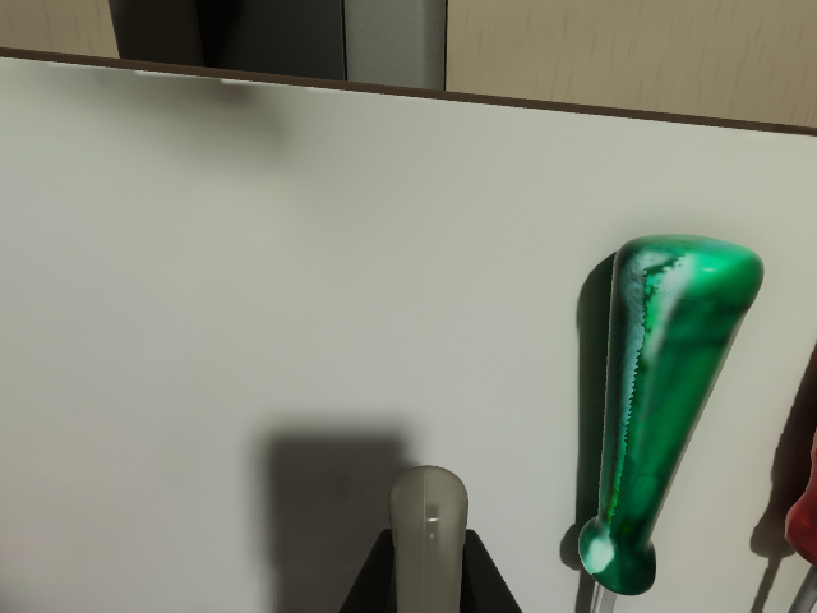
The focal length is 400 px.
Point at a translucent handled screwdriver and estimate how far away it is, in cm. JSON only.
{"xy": [420, 565], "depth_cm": 7.2}
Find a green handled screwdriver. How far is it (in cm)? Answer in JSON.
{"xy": [654, 386], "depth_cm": 8.4}
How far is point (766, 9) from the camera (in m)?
0.705
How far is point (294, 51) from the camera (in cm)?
54.9
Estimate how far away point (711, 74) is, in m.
0.737
